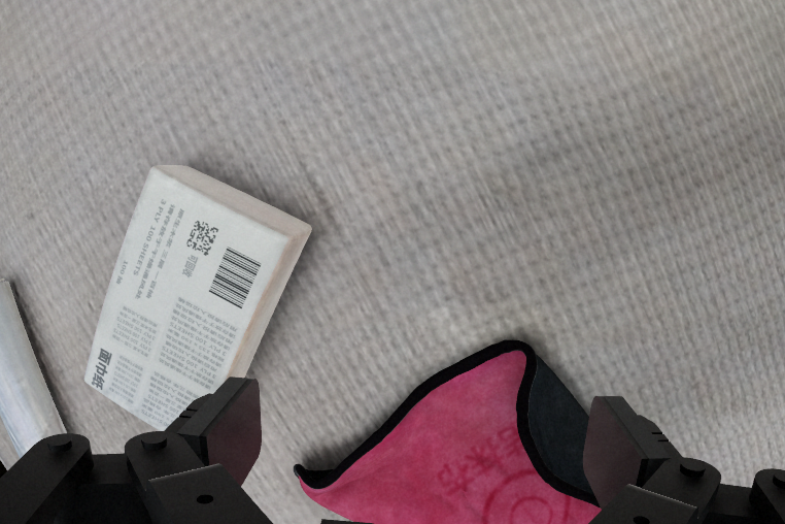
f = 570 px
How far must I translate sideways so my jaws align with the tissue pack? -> left by 0.138 meters
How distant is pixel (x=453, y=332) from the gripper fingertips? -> 0.198 meters
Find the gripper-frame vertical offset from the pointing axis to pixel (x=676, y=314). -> down by 0.019 meters
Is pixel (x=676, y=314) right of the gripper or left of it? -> right
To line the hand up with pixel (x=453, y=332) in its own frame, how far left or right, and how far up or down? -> right by 0.016 meters and down by 0.032 meters
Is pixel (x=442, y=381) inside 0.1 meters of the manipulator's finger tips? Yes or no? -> no
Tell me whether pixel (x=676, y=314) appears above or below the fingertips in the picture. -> above
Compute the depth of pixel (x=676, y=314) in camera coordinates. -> 0.335 meters
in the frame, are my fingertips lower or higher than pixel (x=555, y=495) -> higher
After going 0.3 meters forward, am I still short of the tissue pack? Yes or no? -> no
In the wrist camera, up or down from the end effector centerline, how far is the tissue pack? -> up by 0.009 meters
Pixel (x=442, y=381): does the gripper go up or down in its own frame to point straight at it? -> down
